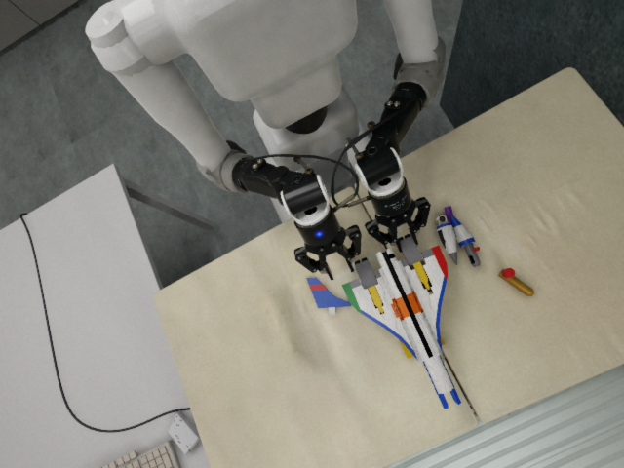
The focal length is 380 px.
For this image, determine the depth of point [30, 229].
1317 mm
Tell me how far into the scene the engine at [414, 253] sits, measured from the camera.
814 mm
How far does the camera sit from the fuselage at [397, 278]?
800 mm
